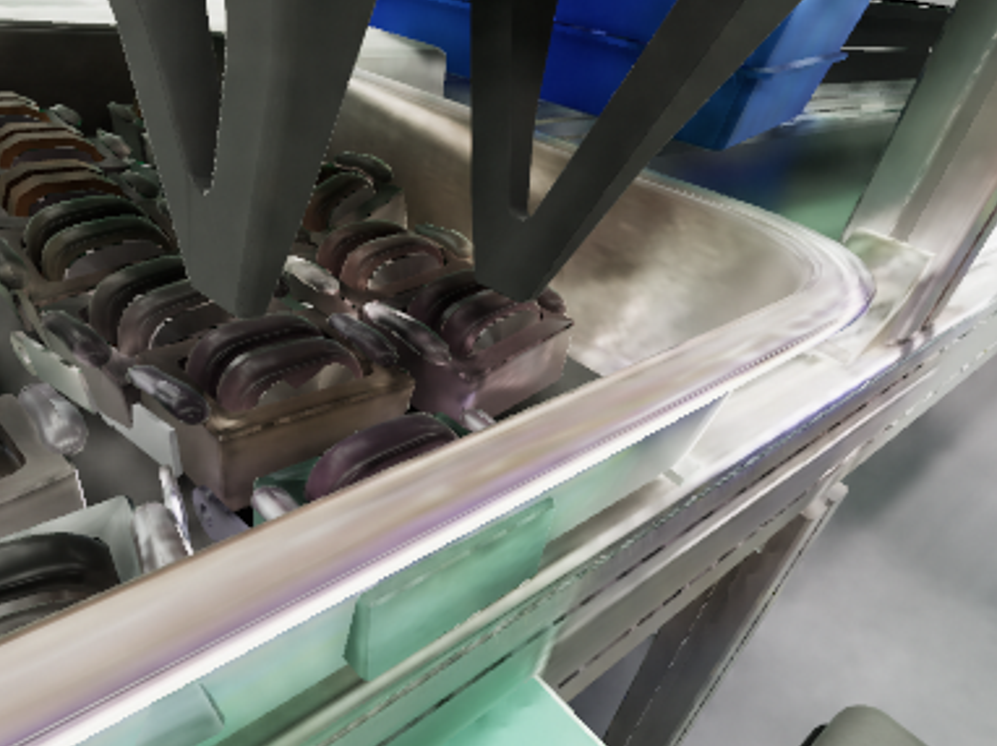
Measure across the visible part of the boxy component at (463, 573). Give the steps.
Actual size ≈ 4.4 cm
Edges: (344, 651), (553, 515)
Apparent size = √((553 - 344)² + (651 - 515)²) = 249 px
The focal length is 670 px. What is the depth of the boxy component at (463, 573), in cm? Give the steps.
Depth = focal length · actual size / apparent size = 670 · 4.4 / 249 = 11.8 cm
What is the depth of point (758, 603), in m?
0.348
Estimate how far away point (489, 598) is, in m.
0.127
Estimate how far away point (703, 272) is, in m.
0.187
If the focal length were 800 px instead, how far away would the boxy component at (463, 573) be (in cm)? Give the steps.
Depth = focal length · actual size / apparent size = 800 · 4.4 / 249 = 14.1 cm
